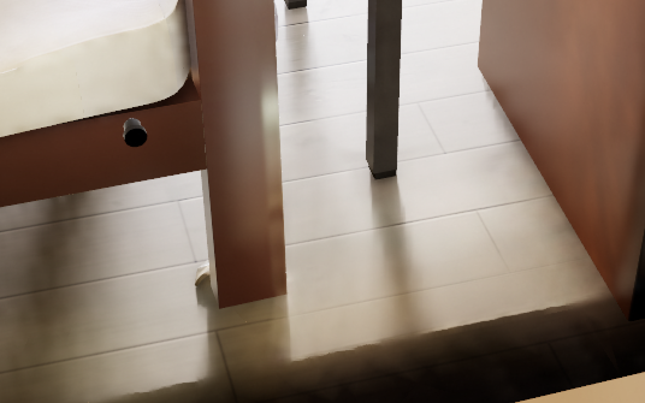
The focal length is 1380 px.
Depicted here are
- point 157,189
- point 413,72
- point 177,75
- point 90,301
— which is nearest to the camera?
point 177,75

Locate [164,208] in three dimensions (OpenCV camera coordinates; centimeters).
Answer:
(-25.9, 1.2, 227.1)

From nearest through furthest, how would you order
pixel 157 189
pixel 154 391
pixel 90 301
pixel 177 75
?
pixel 177 75 < pixel 154 391 < pixel 90 301 < pixel 157 189

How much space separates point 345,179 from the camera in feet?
7.62

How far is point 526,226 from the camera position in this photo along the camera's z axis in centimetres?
222.5

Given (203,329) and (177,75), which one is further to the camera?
(203,329)

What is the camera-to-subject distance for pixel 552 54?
2.18 meters

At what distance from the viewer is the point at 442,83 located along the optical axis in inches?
99.82

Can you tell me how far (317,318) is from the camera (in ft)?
6.79

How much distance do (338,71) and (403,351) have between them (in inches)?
28.58

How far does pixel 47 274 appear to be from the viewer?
215.2cm

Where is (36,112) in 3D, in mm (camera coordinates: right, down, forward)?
(-361, -112, 1755)

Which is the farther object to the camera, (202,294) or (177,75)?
(202,294)

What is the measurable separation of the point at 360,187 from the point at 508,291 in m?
0.34

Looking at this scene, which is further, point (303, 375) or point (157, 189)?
point (157, 189)

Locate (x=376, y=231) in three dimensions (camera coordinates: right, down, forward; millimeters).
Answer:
(86, 48, 2221)

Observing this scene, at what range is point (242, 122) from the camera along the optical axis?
6.173 ft

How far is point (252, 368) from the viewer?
199.3cm

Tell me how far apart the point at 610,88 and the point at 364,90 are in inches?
25.17

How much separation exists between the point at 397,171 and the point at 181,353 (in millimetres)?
536

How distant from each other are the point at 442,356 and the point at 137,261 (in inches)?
20.05

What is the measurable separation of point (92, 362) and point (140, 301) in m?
0.14

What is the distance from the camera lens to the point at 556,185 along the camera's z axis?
2.26 meters
